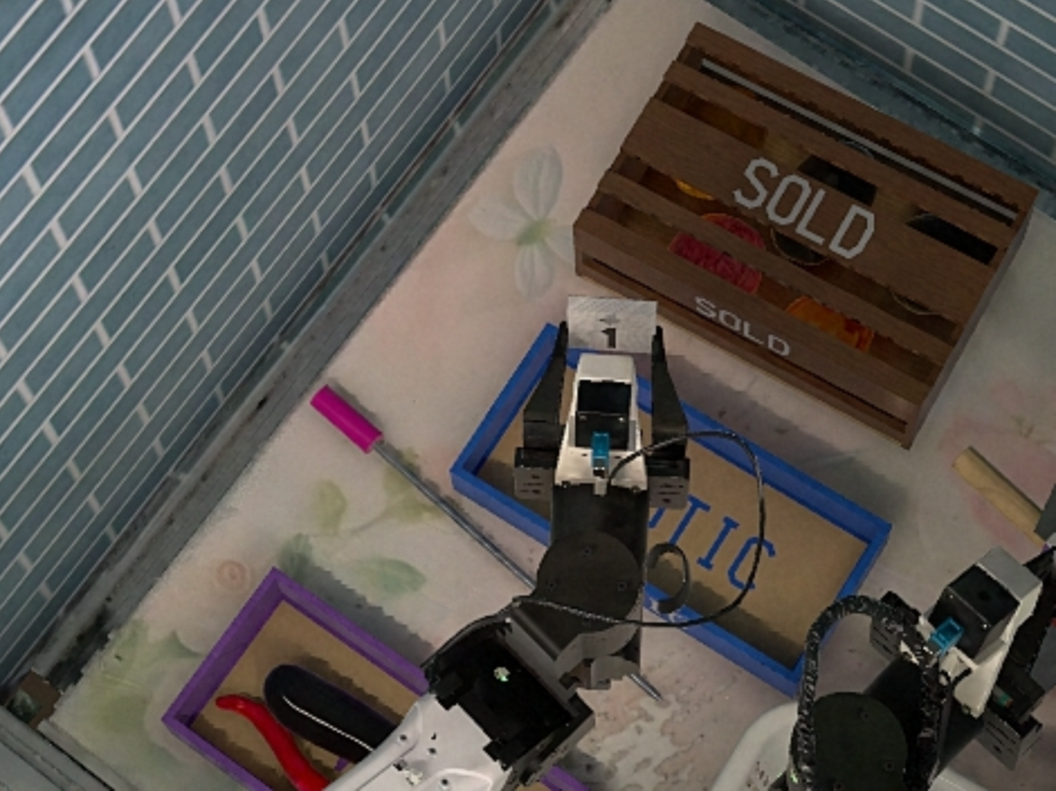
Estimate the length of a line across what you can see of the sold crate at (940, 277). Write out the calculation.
Real span ≈ 26.7 cm
Opposite edges: (626, 137), (978, 323)
Span in pixels = √((978 - 626)² + (323 - 137)²) = 398 px
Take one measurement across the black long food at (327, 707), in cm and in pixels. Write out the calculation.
Real span ≈ 4.0 cm
Opposite edges: (309, 741), (339, 687)
Span in pixels = √((339 - 309)² + (741 - 687)²) = 62 px
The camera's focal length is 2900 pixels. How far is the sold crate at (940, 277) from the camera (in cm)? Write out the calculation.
Distance = focal length · real span / span in pixels = 2900 · 26.7 / 398 = 194.5 cm
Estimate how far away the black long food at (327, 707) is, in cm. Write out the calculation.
Distance = focal length · real span / span in pixels = 2900 · 4.0 / 62 = 187.1 cm
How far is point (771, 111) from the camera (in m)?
2.000
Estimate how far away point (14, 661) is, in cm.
201.8
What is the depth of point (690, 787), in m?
1.915
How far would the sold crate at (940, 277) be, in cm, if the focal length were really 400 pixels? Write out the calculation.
Distance = focal length · real span / span in pixels = 400 · 26.7 / 398 = 26.8 cm
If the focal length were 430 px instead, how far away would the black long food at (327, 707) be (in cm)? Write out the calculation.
Distance = focal length · real span / span in pixels = 430 · 4.0 / 62 = 27.7 cm
